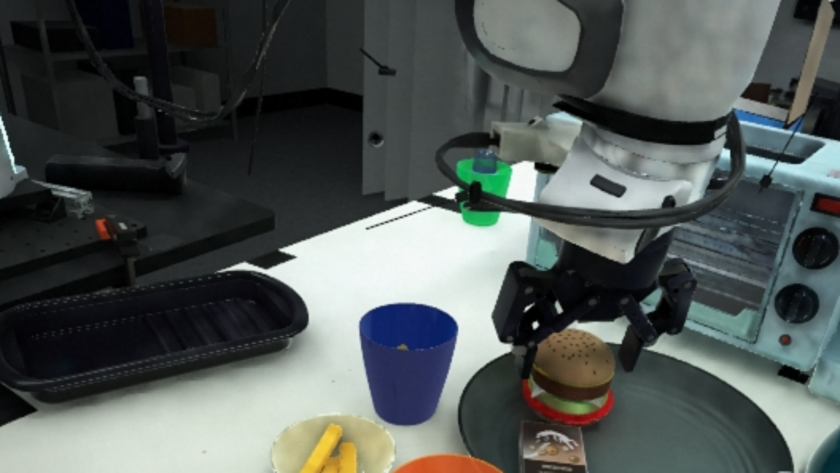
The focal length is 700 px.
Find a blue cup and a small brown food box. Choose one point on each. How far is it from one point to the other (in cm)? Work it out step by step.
Blue cup: at (395, 371), depth ~ 52.5 cm
Small brown food box: at (544, 446), depth ~ 51.7 cm
Gap across the image ~ 12.5 cm
Depth gap = 52.5 - 51.7 = 0.8 cm
Distance = sqrt(gap across the image**2 + depth gap**2) = sqrt(12.5**2 + 0.8**2) = 12.5 cm
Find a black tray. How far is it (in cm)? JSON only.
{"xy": [115, 341], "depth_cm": 62.8}
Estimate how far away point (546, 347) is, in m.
0.561
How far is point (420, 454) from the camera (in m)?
0.535
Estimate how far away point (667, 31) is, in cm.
35.7
